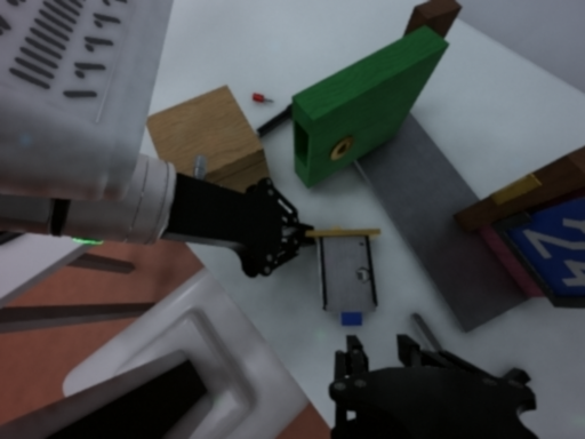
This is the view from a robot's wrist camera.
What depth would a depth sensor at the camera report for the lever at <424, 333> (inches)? 8.8
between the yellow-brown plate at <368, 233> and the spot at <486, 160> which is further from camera spot at <486, 160>
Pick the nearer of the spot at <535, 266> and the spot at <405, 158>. spot at <535, 266>
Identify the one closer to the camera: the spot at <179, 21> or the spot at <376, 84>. spot at <376, 84>
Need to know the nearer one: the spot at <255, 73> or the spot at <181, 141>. spot at <181, 141>
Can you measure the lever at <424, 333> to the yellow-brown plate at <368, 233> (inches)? 4.4
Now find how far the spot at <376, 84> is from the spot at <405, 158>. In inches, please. 5.6
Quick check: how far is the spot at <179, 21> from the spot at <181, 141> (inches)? 13.6
